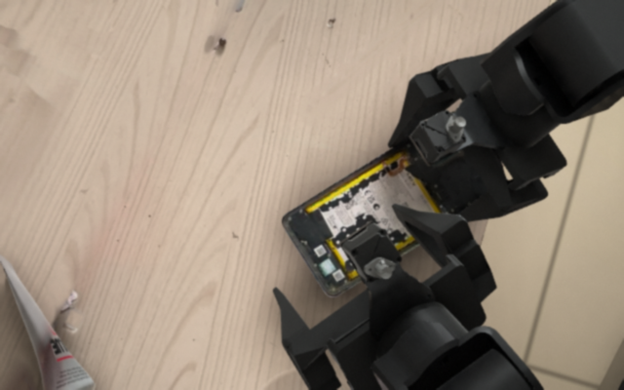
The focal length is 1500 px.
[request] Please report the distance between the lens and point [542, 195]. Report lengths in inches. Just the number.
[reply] 43.6
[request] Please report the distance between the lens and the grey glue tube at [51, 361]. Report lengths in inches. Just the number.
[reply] 44.0
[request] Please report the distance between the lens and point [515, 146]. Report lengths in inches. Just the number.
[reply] 42.0
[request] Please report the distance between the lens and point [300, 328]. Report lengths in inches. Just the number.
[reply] 38.1
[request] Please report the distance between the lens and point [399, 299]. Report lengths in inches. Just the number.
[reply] 37.2
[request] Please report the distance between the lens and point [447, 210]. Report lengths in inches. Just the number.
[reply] 44.8
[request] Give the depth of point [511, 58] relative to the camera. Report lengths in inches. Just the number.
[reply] 40.9
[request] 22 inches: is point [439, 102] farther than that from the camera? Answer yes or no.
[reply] yes
